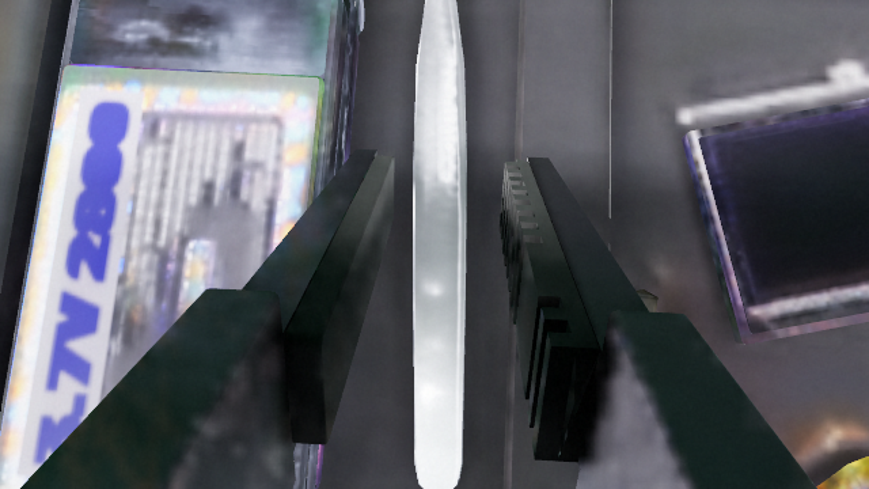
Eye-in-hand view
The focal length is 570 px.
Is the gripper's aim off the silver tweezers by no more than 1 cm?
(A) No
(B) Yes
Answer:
(A) No
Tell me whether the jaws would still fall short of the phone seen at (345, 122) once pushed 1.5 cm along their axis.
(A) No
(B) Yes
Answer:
(B) Yes
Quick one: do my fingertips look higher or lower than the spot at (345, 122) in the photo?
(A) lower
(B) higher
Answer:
(A) lower
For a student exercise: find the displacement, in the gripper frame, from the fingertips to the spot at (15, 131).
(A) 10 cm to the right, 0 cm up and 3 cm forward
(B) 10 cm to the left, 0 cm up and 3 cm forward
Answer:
(B) 10 cm to the left, 0 cm up and 3 cm forward
